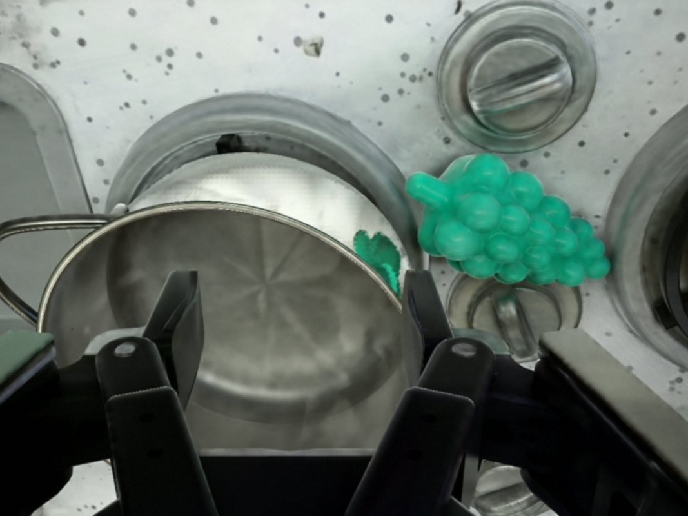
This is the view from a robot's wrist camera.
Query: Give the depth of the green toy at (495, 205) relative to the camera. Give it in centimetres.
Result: about 25 centimetres
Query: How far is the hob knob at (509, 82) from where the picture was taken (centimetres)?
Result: about 24 centimetres
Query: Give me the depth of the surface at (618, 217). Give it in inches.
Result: about 11 inches
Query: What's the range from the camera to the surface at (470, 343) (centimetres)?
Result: about 15 centimetres
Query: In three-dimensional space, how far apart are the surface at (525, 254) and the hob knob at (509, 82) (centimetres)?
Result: about 6 centimetres
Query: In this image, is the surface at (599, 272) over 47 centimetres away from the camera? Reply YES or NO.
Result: NO
